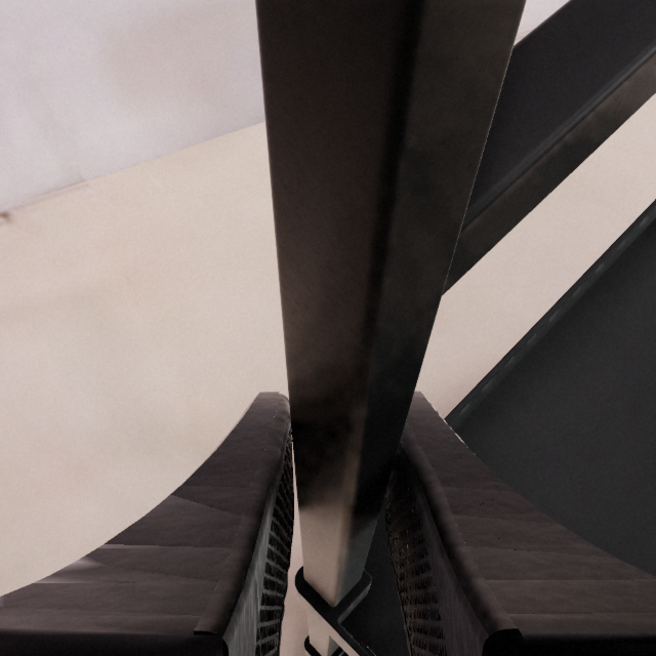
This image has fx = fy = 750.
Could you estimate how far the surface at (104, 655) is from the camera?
Approximately 0.05 m.
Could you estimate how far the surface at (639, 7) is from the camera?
Approximately 0.07 m.
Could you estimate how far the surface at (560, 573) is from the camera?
Approximately 0.07 m.
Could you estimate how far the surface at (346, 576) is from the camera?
Approximately 0.15 m.
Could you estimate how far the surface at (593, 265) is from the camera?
Approximately 0.22 m.
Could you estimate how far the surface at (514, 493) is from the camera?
Approximately 0.08 m.
